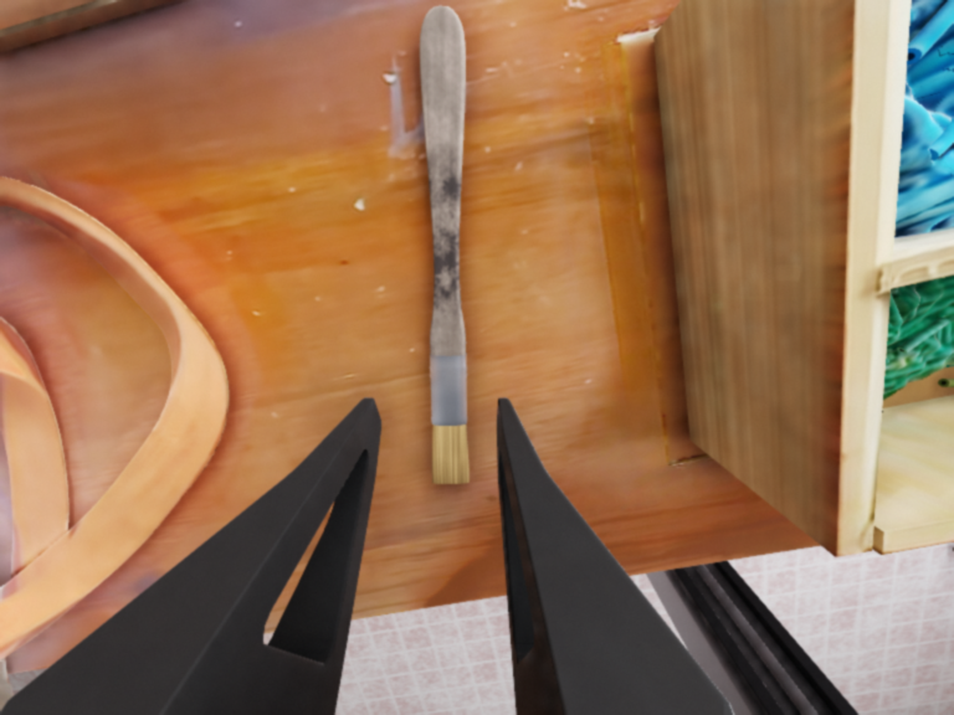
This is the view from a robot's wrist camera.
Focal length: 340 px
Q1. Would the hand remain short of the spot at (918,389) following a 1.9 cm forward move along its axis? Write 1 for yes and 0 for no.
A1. 0

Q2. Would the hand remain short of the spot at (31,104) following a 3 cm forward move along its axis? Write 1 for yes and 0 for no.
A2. 1

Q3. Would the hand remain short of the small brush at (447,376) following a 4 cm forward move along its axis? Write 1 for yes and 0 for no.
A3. 0

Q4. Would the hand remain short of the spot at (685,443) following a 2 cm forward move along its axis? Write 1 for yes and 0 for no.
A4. 0

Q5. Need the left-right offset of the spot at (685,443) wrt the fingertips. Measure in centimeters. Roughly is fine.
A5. 10 right

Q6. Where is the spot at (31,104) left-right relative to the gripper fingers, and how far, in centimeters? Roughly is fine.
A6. 13 left

